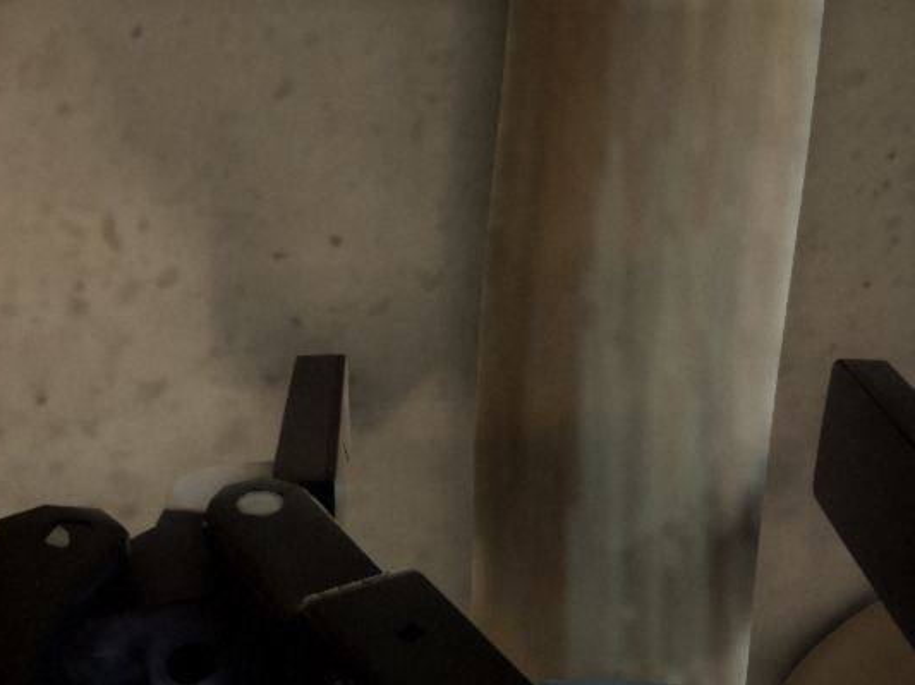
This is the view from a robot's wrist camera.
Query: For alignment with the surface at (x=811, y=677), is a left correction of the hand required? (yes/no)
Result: no
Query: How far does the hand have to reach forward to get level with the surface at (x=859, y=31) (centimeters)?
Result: approx. 1.5 centimeters
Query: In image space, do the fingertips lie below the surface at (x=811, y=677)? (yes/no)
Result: no
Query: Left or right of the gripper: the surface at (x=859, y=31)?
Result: right
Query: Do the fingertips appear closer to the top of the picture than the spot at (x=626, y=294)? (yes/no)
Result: no
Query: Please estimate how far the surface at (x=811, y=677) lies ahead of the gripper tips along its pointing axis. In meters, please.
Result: approx. 0.008 meters
